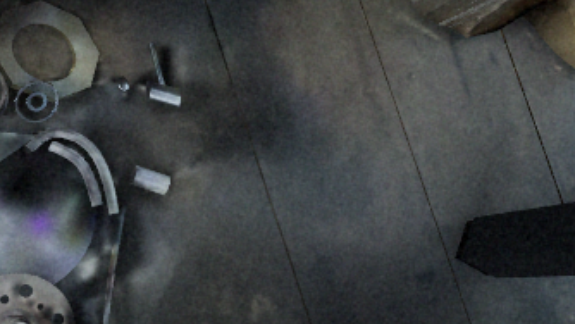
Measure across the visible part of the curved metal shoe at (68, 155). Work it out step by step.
True size ~ 8.3 cm
Opposite edges: (39, 131), (115, 192)
Apparent size = sqrt((115 - 39)**2 + (192 - 131)**2) = 97 px
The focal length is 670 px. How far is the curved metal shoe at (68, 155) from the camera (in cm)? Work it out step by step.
Depth = focal length * true size / apparent size = 670 * 8.3 / 97 = 57.3 cm
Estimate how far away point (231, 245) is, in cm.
65.6
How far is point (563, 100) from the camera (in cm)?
85.4
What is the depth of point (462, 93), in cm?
79.5
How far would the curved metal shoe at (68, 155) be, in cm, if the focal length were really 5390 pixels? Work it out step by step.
Depth = focal length * true size / apparent size = 5390 * 8.3 / 97 = 461.2 cm
